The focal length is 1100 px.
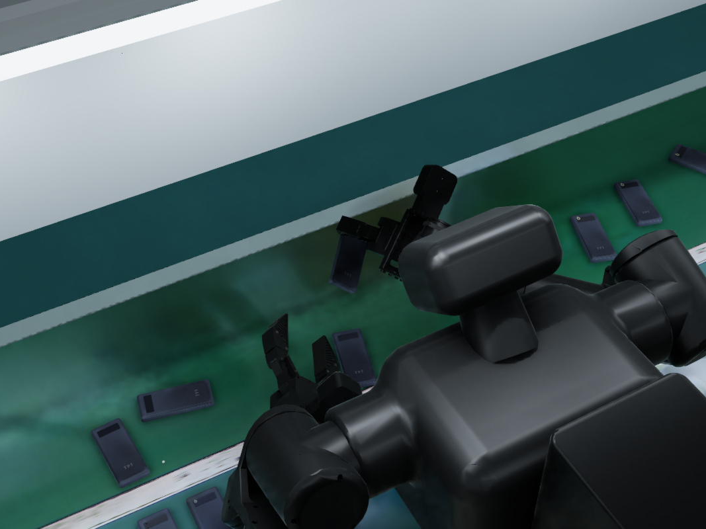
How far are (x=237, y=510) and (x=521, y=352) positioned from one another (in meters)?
0.332

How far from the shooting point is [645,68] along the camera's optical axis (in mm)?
2293

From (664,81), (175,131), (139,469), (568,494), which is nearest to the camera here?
(568,494)

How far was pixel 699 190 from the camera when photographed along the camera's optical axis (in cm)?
203.5

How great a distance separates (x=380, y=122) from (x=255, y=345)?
608 mm

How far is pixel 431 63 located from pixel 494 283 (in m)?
0.244

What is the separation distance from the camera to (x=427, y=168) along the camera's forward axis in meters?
1.584

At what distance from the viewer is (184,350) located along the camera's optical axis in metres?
1.775

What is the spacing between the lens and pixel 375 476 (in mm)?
1075

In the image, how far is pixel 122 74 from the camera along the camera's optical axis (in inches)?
38.02

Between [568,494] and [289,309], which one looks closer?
[568,494]

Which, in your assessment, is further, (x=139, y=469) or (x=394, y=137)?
(x=394, y=137)

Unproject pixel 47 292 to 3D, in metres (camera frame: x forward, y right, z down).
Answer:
(1.861, -0.516, 0.048)

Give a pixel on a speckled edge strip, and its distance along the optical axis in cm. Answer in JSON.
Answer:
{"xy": [128, 504], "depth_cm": 157.5}

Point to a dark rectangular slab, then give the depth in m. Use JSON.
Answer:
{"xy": [356, 248], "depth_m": 1.761}

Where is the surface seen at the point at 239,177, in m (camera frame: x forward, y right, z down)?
(2.060, -0.214, -0.163)

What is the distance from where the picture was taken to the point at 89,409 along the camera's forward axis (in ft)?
5.561

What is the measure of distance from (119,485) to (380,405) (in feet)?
2.114

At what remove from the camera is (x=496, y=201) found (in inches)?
79.36
